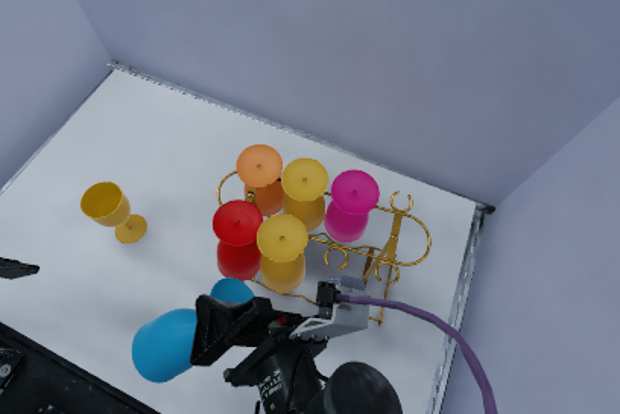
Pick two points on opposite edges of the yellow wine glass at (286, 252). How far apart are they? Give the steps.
Physical span ≈ 6.0 cm
Endpoints: (261, 252), (303, 252)
Span in pixels = 303 - 261 = 42 px
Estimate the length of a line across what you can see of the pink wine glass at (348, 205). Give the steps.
Physical span ≈ 6.1 cm
Endpoints: (331, 201), (370, 211)
Span in pixels = sqrt((370 - 331)^2 + (211 - 201)^2) = 40 px
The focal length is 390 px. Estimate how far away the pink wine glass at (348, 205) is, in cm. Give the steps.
Depth = focal length * physical span / span in pixels = 390 * 6.1 / 40 = 59.5 cm
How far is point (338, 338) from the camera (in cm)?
81.9
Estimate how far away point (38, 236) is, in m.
0.923
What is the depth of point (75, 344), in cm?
80.9
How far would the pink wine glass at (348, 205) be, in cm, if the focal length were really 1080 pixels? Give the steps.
Depth = focal length * physical span / span in pixels = 1080 * 6.1 / 40 = 164.7 cm
